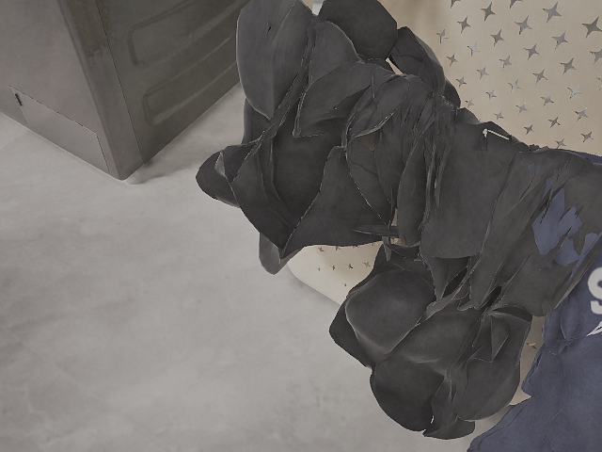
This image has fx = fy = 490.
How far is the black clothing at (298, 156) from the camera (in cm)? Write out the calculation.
Real size ≈ 16.2 cm
Opposite edges: (288, 261), (314, 14)
Apparent size = √((314 - 288)² + (261 - 14)²) = 248 px
Depth = focal length · real size / apparent size = 490 · 16.2 / 248 = 32.0 cm
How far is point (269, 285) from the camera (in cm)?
59.8
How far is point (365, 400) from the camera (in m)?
0.527
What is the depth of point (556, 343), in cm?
33.7
